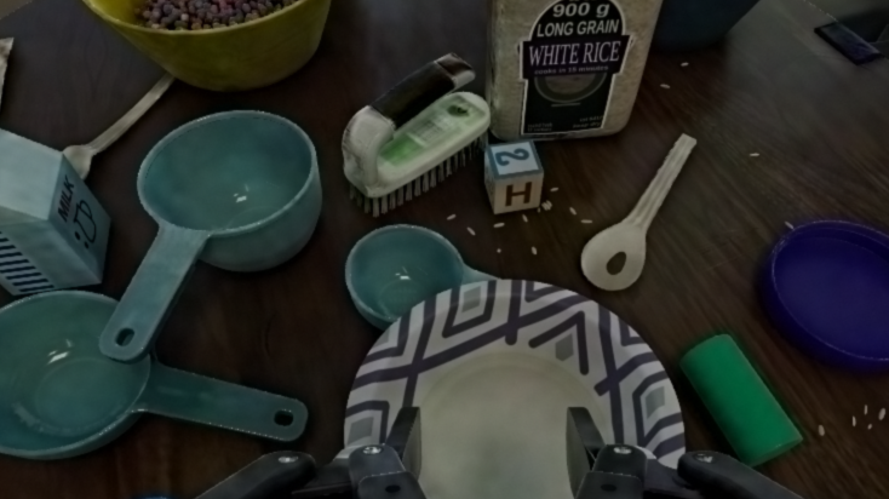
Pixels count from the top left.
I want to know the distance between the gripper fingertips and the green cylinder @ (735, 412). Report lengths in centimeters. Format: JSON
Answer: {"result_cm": 14.2}
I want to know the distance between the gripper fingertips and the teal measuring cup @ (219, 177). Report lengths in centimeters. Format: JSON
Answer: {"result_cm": 26.3}
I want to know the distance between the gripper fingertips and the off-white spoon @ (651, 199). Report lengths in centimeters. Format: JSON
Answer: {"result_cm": 24.1}
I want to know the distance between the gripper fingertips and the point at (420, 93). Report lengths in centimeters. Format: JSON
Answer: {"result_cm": 22.5}
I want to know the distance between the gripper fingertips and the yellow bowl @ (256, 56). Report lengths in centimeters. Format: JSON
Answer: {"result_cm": 33.0}
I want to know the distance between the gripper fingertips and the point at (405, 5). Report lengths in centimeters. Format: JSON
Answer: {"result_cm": 43.1}
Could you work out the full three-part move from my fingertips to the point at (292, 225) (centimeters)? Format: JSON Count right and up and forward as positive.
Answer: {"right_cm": -10.4, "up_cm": 6.5, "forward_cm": 13.1}
